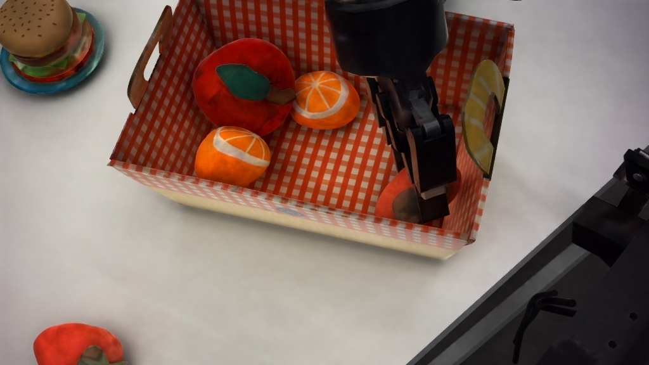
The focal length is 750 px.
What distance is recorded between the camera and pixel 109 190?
0.63 m

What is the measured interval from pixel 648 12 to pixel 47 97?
1.791 feet

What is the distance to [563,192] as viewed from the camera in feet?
1.96

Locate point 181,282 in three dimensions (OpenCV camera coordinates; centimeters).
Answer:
(-11.3, 7.9, 59.0)

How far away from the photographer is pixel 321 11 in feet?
1.93

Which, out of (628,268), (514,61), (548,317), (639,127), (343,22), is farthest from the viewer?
(548,317)

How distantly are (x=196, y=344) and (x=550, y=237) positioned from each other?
288 millimetres

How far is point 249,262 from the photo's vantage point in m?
0.59

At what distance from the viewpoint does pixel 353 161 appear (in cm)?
61.4

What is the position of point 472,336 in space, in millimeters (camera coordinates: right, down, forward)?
(225, 233, 1137)

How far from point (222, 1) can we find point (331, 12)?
174 millimetres

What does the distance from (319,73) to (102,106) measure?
0.669 ft

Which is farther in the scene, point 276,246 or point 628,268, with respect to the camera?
point 276,246

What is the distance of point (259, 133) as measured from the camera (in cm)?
59.8

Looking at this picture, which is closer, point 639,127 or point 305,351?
point 305,351

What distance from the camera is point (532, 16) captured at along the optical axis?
0.68 m

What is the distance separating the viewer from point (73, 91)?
684 millimetres

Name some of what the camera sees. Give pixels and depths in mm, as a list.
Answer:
- toy orange [219, 151]: 572 mm
- toy food [70, 39]: 659 mm
